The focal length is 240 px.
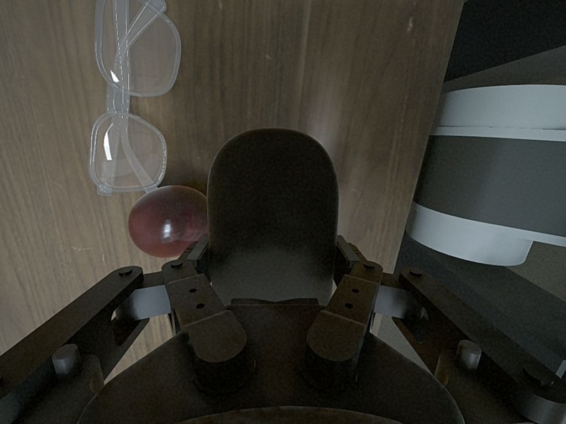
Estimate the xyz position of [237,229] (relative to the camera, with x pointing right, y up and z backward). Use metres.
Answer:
(-0.022, -0.009, -0.118)

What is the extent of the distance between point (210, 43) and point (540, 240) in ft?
1.778

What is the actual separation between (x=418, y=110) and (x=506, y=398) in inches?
7.55

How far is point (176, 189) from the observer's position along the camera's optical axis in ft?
0.576

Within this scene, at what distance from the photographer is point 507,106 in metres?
0.374

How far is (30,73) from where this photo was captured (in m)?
0.177

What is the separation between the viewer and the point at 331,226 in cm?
12.3

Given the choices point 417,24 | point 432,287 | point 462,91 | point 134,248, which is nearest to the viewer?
point 432,287

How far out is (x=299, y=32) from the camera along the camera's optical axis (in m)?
0.174

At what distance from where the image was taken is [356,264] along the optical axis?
110 millimetres

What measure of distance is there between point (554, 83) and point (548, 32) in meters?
1.061

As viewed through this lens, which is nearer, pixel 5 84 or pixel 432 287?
pixel 432 287

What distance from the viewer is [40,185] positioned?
20.2 cm

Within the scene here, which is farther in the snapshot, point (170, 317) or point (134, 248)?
point (134, 248)

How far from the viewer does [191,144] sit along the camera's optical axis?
0.641 feet

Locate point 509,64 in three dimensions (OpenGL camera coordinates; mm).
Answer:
(361, 234, -384)
